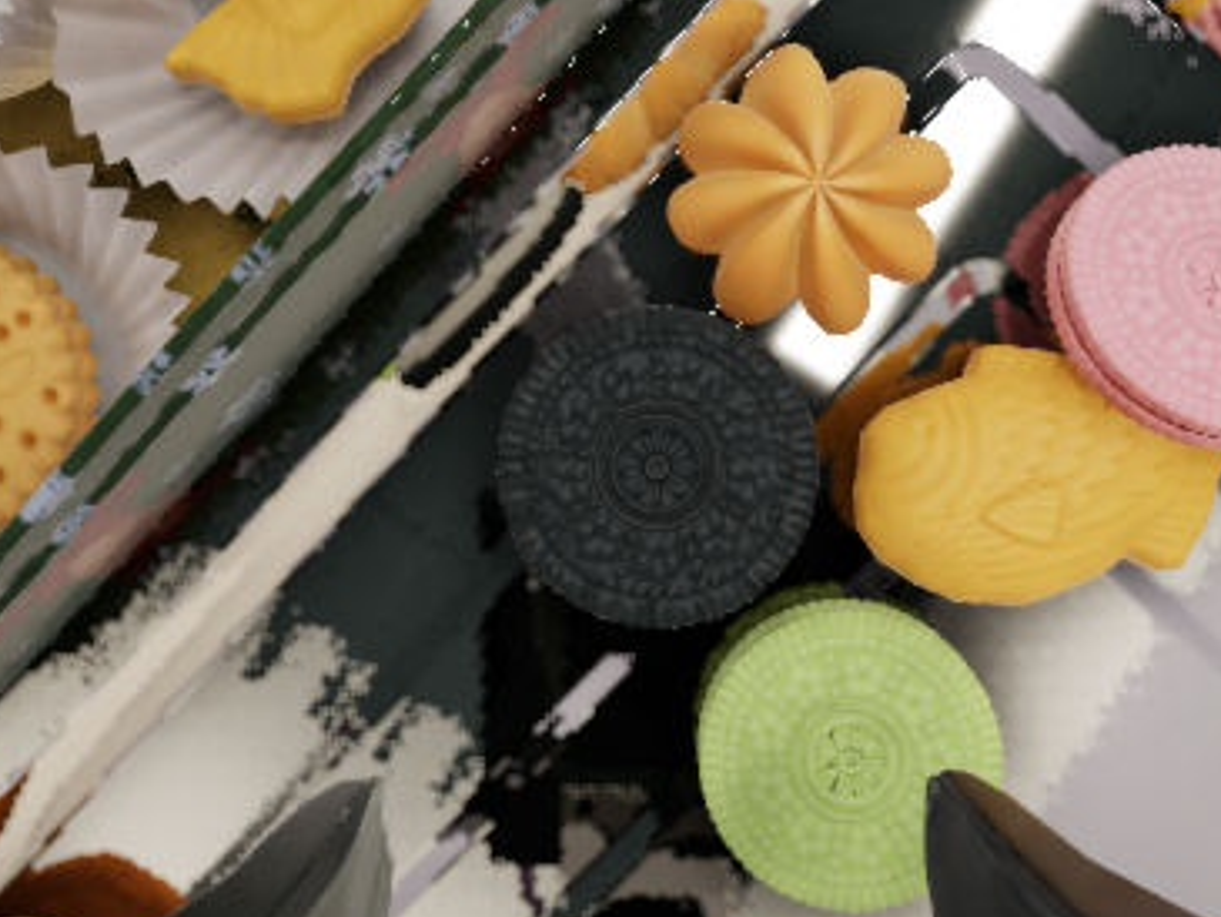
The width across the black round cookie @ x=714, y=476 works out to 4.6 cm.
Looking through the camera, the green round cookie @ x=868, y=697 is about 17.4 cm away.
